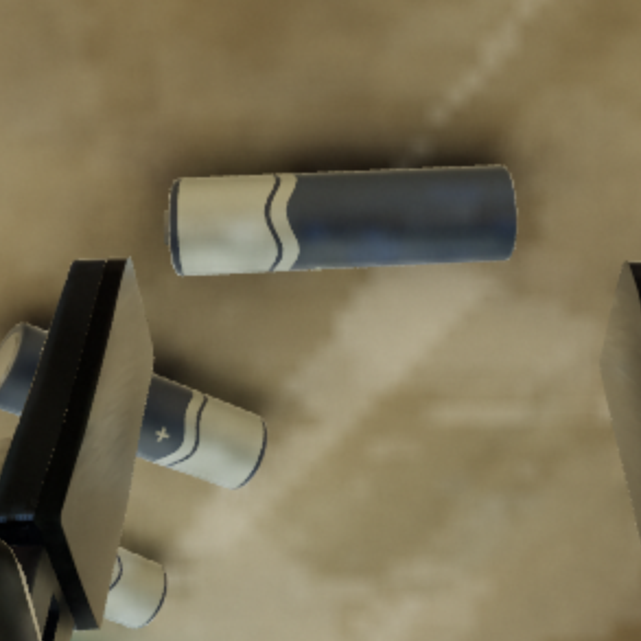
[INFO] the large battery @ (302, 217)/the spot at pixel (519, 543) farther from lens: The spot at pixel (519, 543).
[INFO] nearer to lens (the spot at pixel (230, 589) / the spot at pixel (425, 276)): The spot at pixel (425, 276).
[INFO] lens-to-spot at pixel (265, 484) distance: 21 cm.
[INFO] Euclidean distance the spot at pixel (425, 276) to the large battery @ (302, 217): 4 cm.
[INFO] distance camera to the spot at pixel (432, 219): 13 cm.
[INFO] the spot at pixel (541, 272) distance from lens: 16 cm.
